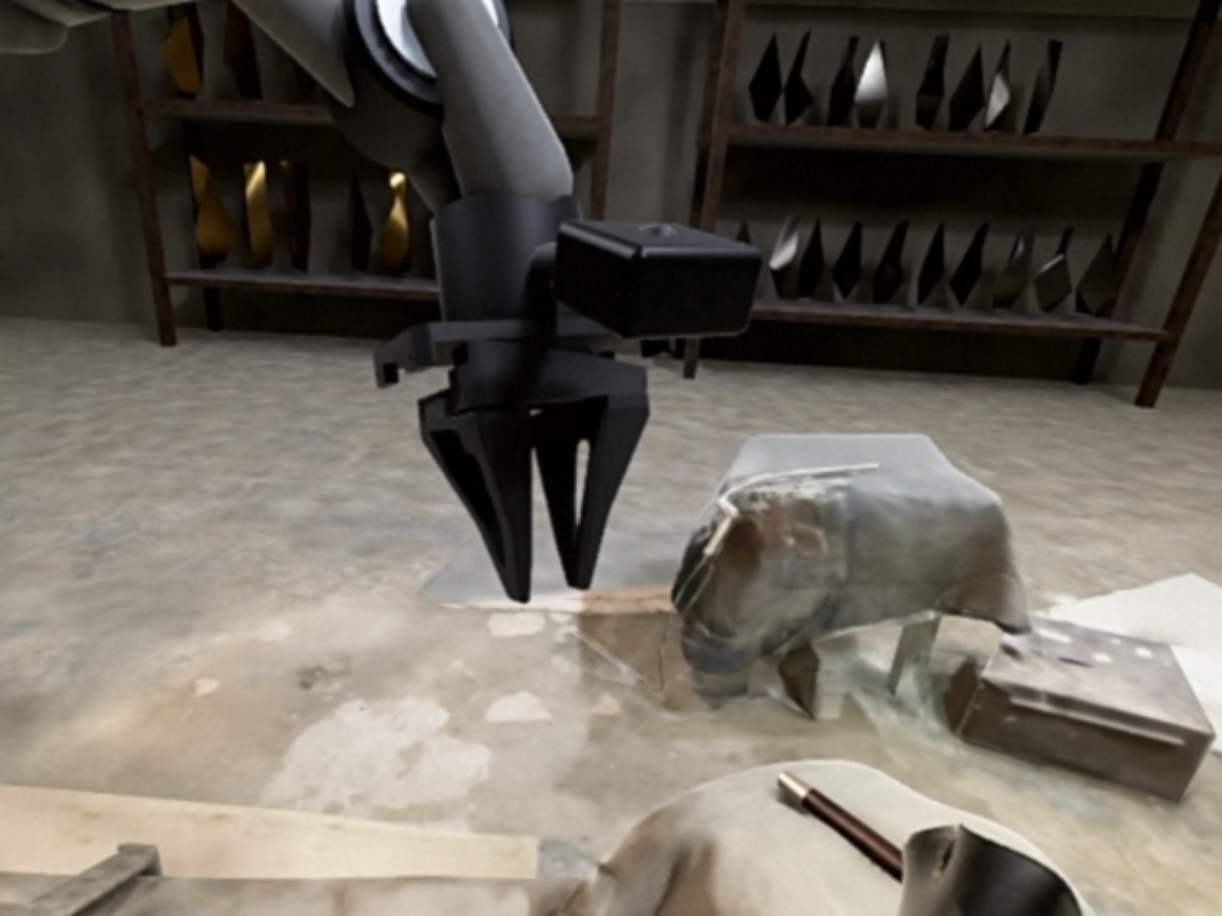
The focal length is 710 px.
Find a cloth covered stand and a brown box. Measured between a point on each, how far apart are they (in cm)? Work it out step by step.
Cloth covered stand: at (790, 528), depth ≈ 73.3 cm
Brown box: at (1118, 687), depth ≈ 73.0 cm
Gap across the image ≈ 37.5 cm
Depth gap = 73.3 − 73.0 = 0.3 cm
Distance = √(gap across the image² + depth gap²) = √(37.5² + 0.3²) = 37.5 cm
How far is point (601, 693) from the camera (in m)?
0.84
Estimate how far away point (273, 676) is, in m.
0.85
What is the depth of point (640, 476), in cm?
154.7
